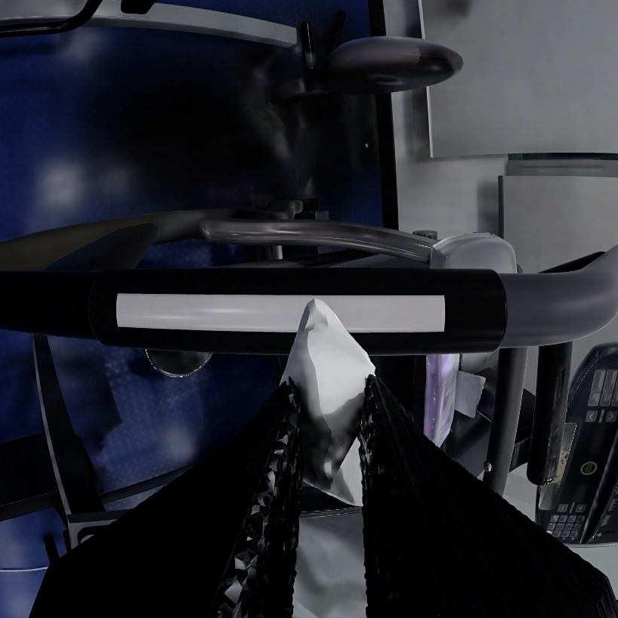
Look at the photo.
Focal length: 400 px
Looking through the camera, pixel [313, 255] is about 81.2 centimeters away.
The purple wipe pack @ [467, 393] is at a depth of 66.8 centimeters.
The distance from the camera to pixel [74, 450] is 47.8 centimeters.
